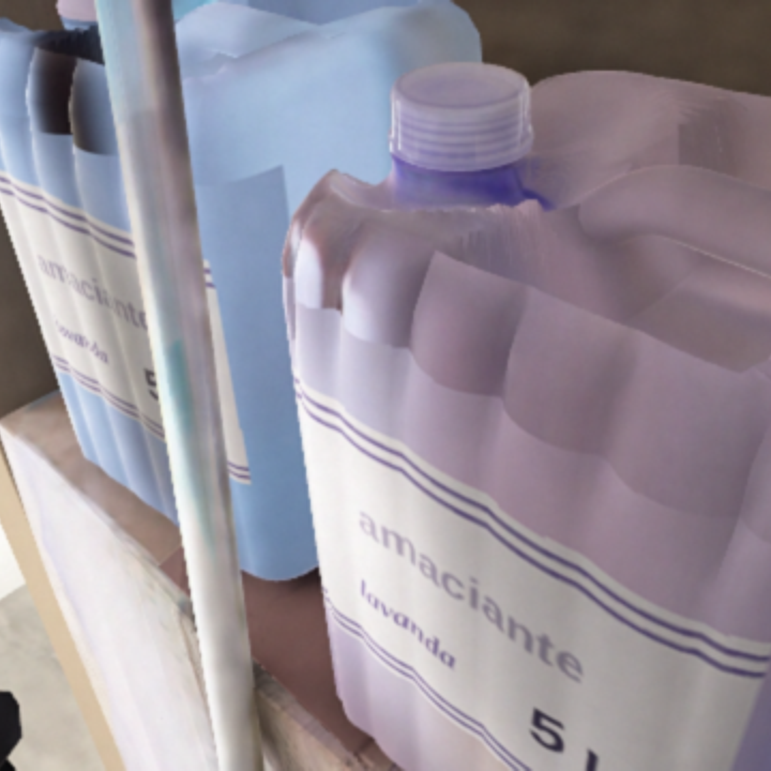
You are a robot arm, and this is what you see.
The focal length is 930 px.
> fingers -> the broom handle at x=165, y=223: lateral, vertical, depth (meters)? No need to be exact.
left: 0.09 meters; up: 0.05 meters; forward: 0.21 meters
> How much more must the gripper move forward for its fingers to be level with the bottle cap at x=497, y=133 (meters)? No need to be exact.
0.22 meters
> How far to the side of the end effector does the bottle cap at x=497, y=133 lie (meters)? No need to be exact.
right: 0.02 meters
> Tell me the sideways distance I'd have to cover to line up with point x=140, y=403. (Unit: meters) No need to be exact.
left: 0.14 meters
